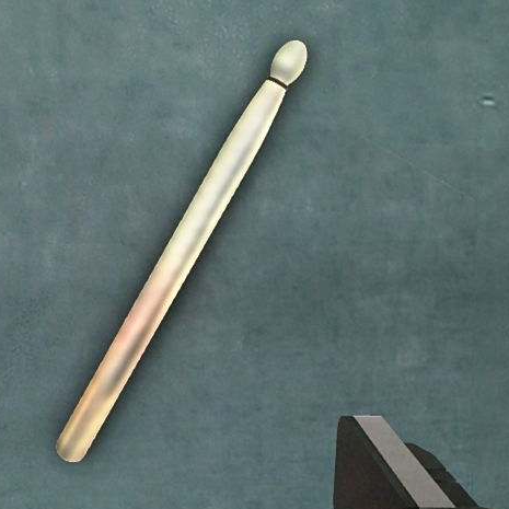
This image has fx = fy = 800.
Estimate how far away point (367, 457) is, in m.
0.128
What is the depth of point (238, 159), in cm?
38.8
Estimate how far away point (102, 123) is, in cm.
40.2
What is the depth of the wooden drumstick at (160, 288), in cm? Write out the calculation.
Actual size ≈ 23.9 cm
Edge pixels: (64, 459), (300, 41)
Apparent size = sqrt((300 - 64)^2 + (459 - 41)^2) = 480 px
Depth = focal length * actual size / apparent size = 800 * 23.9 / 480 = 39.8 cm
